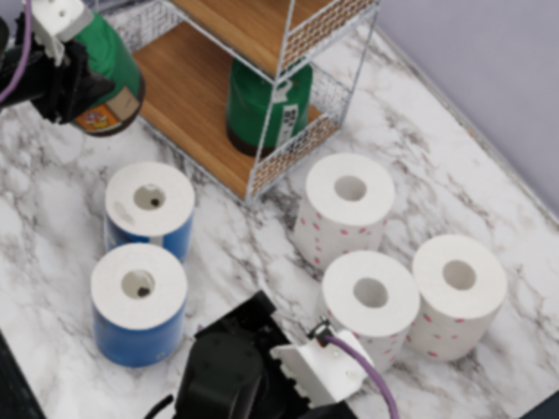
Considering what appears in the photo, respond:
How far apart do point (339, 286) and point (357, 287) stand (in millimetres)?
34

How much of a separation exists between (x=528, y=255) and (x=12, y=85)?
29.75 inches

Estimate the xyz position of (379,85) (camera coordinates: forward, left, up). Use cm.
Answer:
(150.0, -14.7, 18.3)

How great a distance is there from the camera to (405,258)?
4.382ft

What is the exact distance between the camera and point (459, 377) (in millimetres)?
1250

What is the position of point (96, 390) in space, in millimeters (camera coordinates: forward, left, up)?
(1182, 213, -210)

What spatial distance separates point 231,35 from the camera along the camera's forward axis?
1.17 metres

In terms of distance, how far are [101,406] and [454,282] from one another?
44.4cm

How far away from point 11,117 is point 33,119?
1.19 inches

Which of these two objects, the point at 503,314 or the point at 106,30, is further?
the point at 503,314

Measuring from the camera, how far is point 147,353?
3.854 feet

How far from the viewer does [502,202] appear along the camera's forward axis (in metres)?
1.41

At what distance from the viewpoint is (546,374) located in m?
1.27

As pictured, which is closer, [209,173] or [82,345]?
[82,345]

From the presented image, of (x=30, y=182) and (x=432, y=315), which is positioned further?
(x=30, y=182)

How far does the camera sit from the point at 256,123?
4.332 feet

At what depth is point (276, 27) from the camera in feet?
3.90
